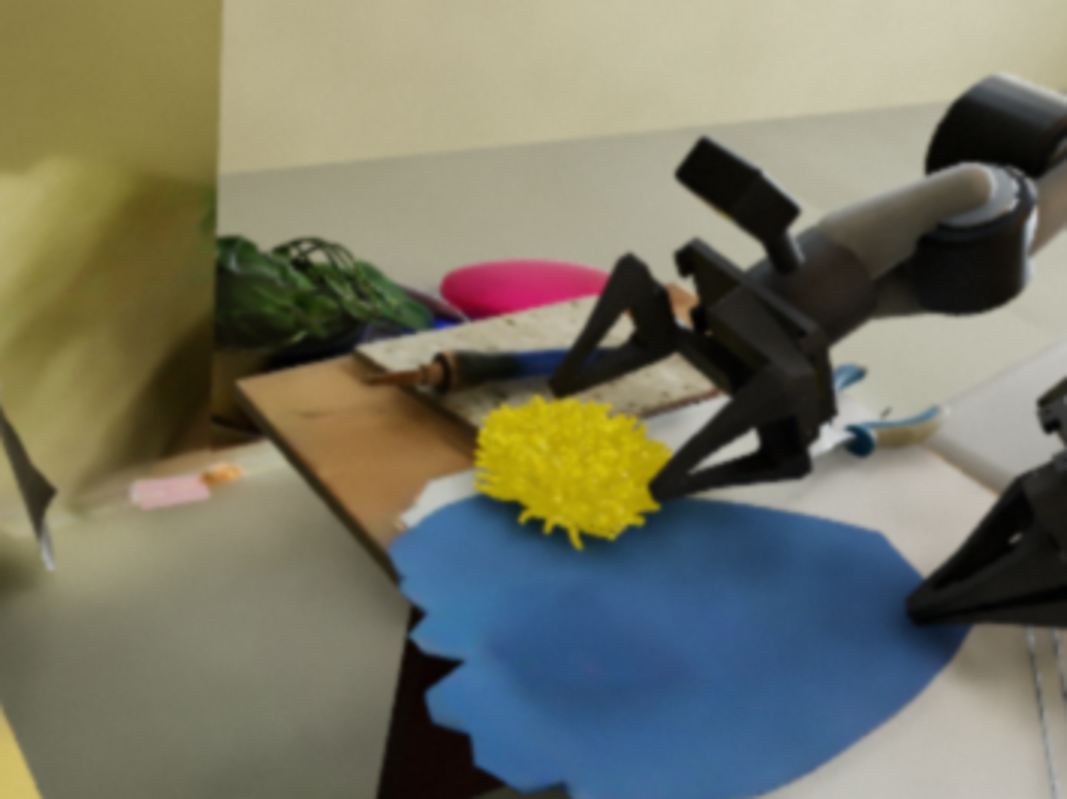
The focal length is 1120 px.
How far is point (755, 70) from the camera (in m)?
2.057
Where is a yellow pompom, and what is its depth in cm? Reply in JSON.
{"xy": [547, 447], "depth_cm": 54.8}
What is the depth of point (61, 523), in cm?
97.6
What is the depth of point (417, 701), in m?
0.688
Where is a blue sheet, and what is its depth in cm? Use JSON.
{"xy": [664, 719], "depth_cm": 45.8}
